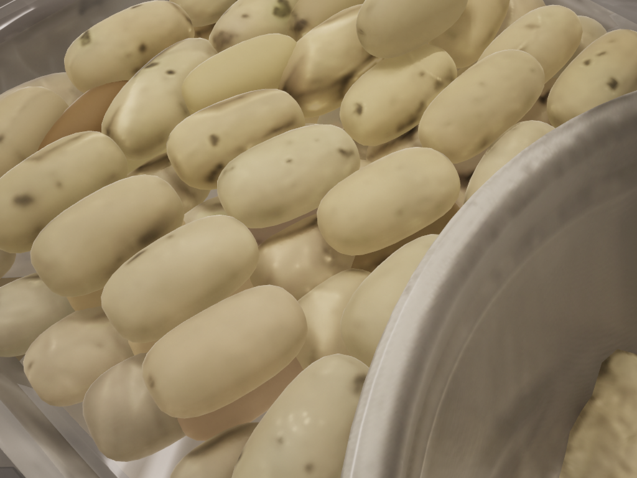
the pale yellow oval food near (254, 348) grip opening	29 mm
estimated depth of the pale yellow oval food near (254, 348)	205 mm
the pale yellow oval food near (254, 348) length	52 mm
